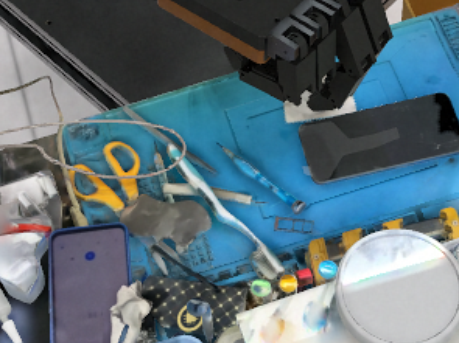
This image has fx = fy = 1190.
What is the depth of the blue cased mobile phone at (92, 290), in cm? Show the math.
True size ~ 6.7 cm
Opposite edges: (49, 290), (117, 290)
Size in pixels = 117 - 49 = 68 px
Depth = focal length * true size / size in pixels = 1190 * 6.7 / 68 = 117.2 cm
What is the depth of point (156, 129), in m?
1.269
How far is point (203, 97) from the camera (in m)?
1.288
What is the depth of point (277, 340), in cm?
103.6
